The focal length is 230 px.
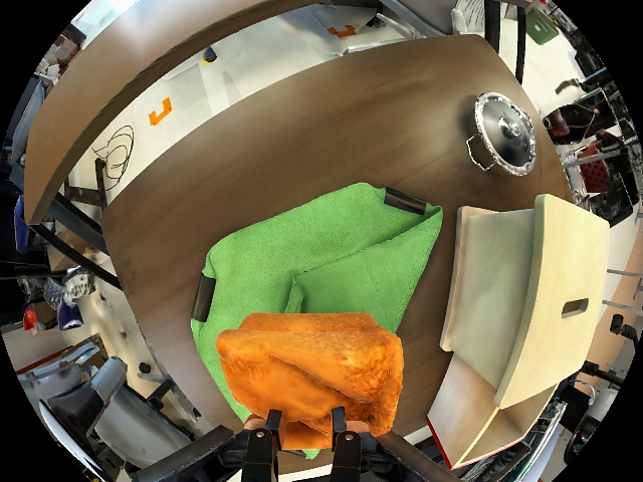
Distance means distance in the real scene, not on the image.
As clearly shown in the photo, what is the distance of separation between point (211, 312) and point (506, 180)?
0.355 metres

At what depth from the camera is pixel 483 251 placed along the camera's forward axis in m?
0.163

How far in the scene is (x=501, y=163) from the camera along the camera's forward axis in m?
0.169

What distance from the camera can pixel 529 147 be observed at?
171 mm

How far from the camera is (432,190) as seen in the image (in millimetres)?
202

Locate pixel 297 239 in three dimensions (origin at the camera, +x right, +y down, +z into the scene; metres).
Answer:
(-0.020, -0.001, 0.197)

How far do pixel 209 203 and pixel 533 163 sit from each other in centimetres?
35.2

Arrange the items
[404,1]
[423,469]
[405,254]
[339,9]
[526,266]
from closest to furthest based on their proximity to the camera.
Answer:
[423,469] < [526,266] < [405,254] < [404,1] < [339,9]

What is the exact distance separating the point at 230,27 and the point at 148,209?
0.200 m

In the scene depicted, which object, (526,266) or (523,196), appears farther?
(523,196)

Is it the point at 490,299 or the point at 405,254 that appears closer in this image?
the point at 490,299

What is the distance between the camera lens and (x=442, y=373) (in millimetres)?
207

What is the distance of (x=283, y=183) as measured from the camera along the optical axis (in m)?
0.201

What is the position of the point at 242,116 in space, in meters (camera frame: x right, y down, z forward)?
(-0.080, -0.125, 0.199)

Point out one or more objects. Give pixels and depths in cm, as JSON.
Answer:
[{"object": "wooden box", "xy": [511, 301], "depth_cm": 12.1}, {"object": "silver pot lid", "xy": [507, 125], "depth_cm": 16.7}]

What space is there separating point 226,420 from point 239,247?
22.2cm

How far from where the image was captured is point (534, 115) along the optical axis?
0.655 ft

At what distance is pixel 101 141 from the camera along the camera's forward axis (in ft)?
2.864
